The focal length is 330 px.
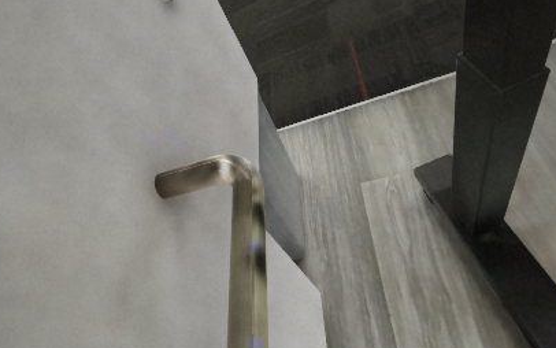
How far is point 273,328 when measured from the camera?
0.41m

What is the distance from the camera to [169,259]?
102 mm

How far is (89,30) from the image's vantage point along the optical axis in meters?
0.10

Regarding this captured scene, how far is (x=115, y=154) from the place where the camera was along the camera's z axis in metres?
0.09

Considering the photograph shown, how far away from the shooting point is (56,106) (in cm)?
7.7

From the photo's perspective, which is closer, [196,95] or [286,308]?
[196,95]

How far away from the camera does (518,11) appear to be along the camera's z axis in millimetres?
331

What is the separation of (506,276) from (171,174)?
2.334ft

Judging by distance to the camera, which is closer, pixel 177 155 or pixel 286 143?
pixel 177 155

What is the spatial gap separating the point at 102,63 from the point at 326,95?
1.15 metres

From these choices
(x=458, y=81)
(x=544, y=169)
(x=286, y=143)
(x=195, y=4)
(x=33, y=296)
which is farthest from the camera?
(x=286, y=143)

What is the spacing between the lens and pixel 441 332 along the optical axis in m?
0.69

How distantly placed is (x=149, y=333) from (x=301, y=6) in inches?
67.87

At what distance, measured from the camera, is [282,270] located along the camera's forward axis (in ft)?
1.67

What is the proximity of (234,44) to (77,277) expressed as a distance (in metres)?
0.21

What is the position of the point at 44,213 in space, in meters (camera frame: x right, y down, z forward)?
(-0.051, 0.008, 0.065)

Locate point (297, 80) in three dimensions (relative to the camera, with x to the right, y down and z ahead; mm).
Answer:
(59, -351, 1313)

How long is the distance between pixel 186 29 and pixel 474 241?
69.9 centimetres

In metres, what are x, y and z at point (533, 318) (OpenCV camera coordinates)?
(0.418, 0.245, 0.583)

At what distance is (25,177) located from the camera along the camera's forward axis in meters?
0.06

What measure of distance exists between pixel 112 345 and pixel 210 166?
0.06 meters

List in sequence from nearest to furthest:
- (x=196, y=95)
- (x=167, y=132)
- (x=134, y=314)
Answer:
(x=134, y=314), (x=167, y=132), (x=196, y=95)

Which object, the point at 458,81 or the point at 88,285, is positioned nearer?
the point at 88,285
